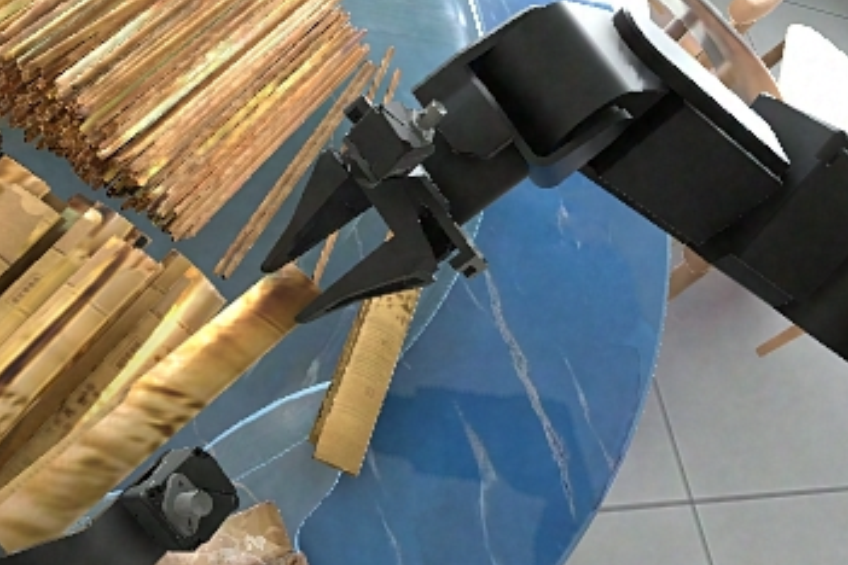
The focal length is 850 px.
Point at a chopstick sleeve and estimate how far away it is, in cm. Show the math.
Position in the image: (93, 459)
Opposite edges: (132, 384), (173, 435)
Size in pixels = sqrt((173 - 132)**2 + (435 - 384)**2) = 65 px
True size ~ 3.3 cm
Depth = focal length * true size / size in pixels = 850 * 3.3 / 65 = 43.2 cm
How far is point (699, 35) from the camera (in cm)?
117.9
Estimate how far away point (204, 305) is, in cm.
55.9
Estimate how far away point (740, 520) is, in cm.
178.5
